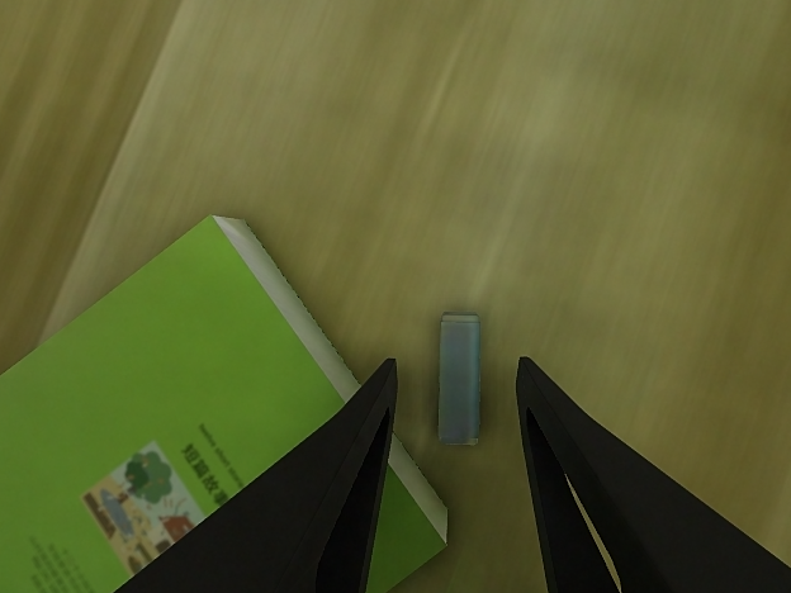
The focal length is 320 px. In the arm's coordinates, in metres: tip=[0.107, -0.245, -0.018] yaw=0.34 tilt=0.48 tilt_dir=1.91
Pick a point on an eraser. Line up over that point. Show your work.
Eraser: pixel (464, 389)
Spot straight below the gripper: (455, 356)
Gap right in the image ~ 0.003 m
Gap up in the image ~ -0.013 m
Image right, in the arm's axes = (cos(yaw), sin(yaw)) = (cos(0.34), sin(0.34)) = (0.943, 0.333)
Image up, in the arm's axes = (-sin(yaw), cos(yaw)) = (-0.333, 0.943)
Move = gap right * image right + gap up * image up = 0.003 * (0.943, 0.333) + (-0.013) * (-0.333, 0.943) = (0.007, -0.011) m
Goal = tip + move = (0.107, -0.245) + (0.007, -0.011) = (0.114, -0.256) m
Distance to move = sqrt(0.007**2 + (-0.011)**2) = 0.013 m
Lined up to begin with (within 0.02 m)? 0.013 < 0.02, so yes
